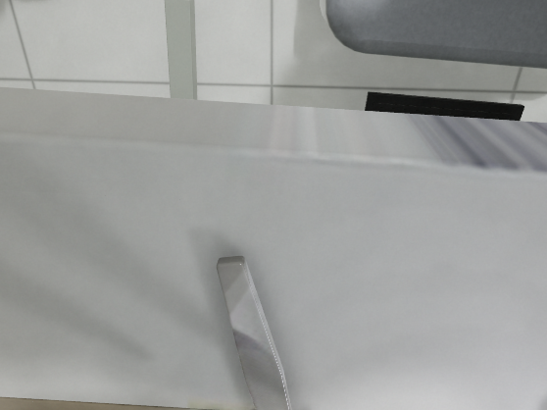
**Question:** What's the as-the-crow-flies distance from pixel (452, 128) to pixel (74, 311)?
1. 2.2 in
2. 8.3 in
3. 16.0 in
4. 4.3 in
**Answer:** 4

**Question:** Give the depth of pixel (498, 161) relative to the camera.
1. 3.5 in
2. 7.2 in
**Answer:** 1

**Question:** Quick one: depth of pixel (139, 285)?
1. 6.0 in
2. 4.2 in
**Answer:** 2

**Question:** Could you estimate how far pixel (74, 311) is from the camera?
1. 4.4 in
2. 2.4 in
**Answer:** 1

